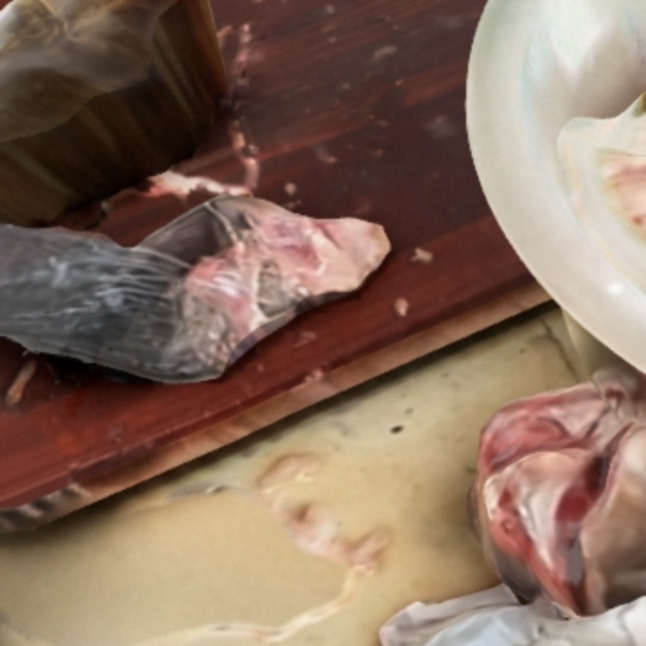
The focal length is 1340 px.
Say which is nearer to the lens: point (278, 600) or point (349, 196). Point (278, 600)
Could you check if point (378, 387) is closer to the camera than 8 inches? No
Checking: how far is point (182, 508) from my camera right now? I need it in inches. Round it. 16 inches
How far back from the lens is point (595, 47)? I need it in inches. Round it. 16 inches
